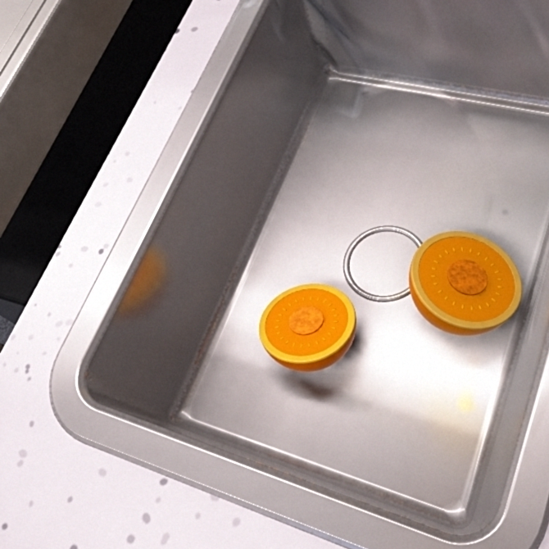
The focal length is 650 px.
gripper opening for the orange fruit seen at (456, 290): 1.9 inches
the orange seen at (291, 325) width estimate: 1.7 inches
the orange seen at (291, 325) distance from lens: 10.9 inches
distance between the orange seen at (291, 325) and the orange fruit seen at (456, 290): 2.8 inches
